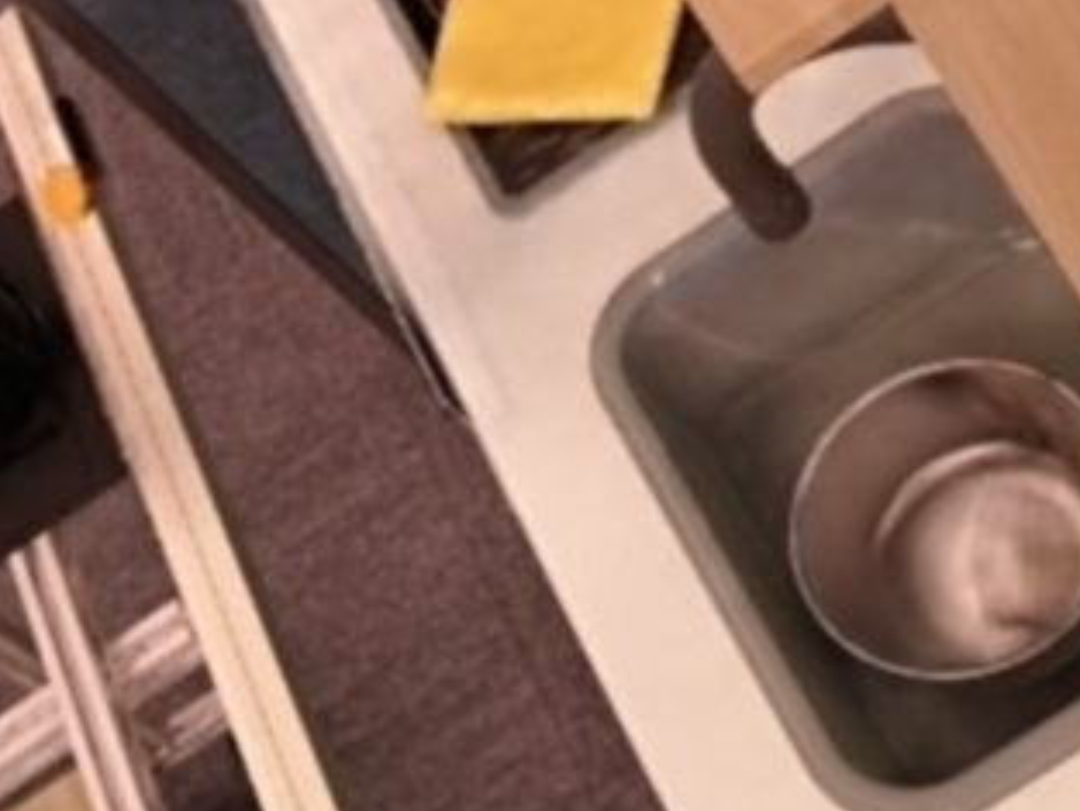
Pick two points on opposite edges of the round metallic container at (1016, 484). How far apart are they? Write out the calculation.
Real size ≈ 11.6 cm
Opposite edges: (960, 359), (960, 690)
Size in the image = 690 - 359 = 331 px
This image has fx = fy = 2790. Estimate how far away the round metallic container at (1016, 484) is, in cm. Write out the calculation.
Depth = focal length × real size / size in the image = 2790 × 11.6 / 331 = 97.8 cm
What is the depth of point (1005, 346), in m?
1.03
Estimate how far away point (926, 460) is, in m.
1.01
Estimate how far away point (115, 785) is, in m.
1.05
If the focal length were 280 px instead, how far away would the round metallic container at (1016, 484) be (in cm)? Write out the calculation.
Depth = focal length × real size / size in the image = 280 × 11.6 / 331 = 9.8 cm
